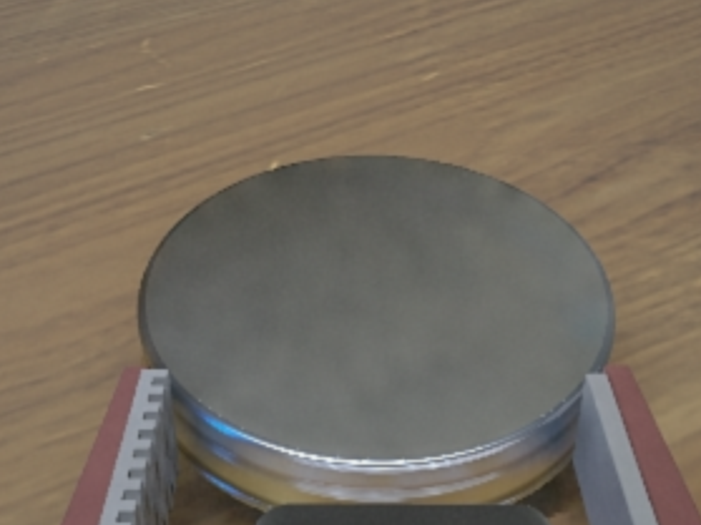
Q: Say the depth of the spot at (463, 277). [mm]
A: 184 millimeters.
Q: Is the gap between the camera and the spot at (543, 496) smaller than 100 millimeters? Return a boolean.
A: False
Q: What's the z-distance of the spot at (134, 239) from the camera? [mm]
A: 237 millimeters.
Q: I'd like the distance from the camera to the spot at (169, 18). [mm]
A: 323 millimeters.
